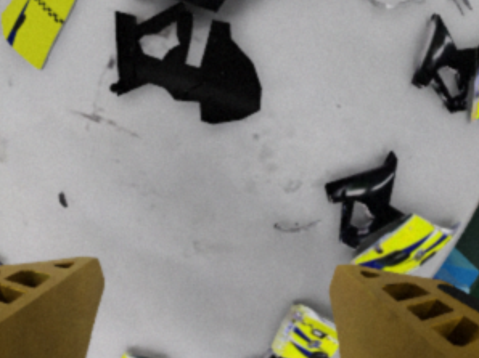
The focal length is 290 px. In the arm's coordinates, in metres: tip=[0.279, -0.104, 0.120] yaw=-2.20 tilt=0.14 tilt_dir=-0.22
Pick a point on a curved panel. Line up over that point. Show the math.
Curved panel: pixel (391, 251)
Where the gripper would land: (225, 204)
Offset right in the image ≈ 0.092 m
Offset up in the image ≈ -0.021 m
Image right, in the arm's axes = (cos(yaw), sin(yaw)) = (cos(-2.20), sin(-2.20)) = (-0.589, -0.808)
Image up, in the arm's axes = (-sin(yaw), cos(yaw)) = (0.808, -0.589)
Move = offset right × image right + offset up × image up = 0.092 × (-0.589, -0.808) + (-0.021) × (0.808, -0.589) = (-0.071, -0.062) m
Target = tip + move = (0.279, -0.104) + (-0.071, -0.062) = (0.208, -0.166) m
Distance to move = √((-0.071)² + (-0.062)²) = 0.094 m
Lined up to begin with (within 0.02 m)? 0.094 ≥ 0.02, so no
